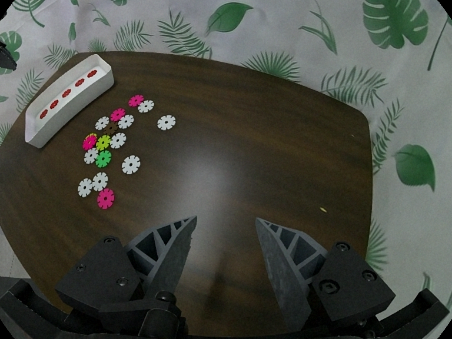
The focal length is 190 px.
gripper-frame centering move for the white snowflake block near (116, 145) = 0.189 m to the left and 0.038 m up
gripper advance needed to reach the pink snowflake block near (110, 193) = 0.118 m
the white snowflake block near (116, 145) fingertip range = 0.256 m
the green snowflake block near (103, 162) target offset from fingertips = 0.204 m to the left, 0.012 m up and 0.148 m forward
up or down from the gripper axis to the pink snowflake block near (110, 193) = down
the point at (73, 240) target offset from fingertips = 0.238 m to the left, 0.095 m down and 0.068 m forward
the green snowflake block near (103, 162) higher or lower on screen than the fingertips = higher
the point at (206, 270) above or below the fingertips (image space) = below
